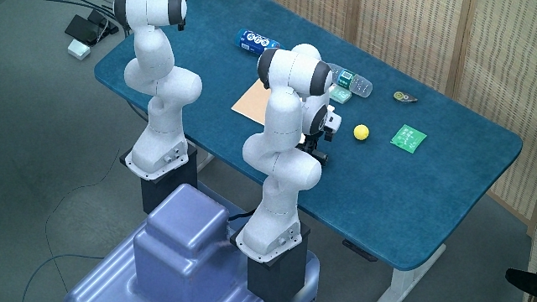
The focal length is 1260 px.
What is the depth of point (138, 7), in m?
3.722
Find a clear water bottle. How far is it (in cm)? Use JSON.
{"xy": [341, 77], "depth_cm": 445.7}
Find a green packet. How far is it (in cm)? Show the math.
Position in the image: (406, 137)
Edge pixels: (397, 133), (419, 144)
Span in the image = sqrt((419 - 397)^2 + (144 - 133)^2) = 25 px
Real span ≈ 8.8 cm
Depth = focal length * real span / span in the image = 1260 * 8.8 / 25 = 443.5 cm
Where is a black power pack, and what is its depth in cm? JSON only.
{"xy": [96, 27], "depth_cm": 565.4}
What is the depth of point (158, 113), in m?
4.074
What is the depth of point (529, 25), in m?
4.317
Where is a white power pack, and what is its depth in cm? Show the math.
Position in the image: (81, 50)
Edge pixels: (69, 44), (87, 55)
Span in the image = sqrt((87 - 69)^2 + (55 - 44)^2) = 21 px
Real span ≈ 9.1 cm
Depth = focal length * real span / span in the image = 1260 * 9.1 / 21 = 546.0 cm
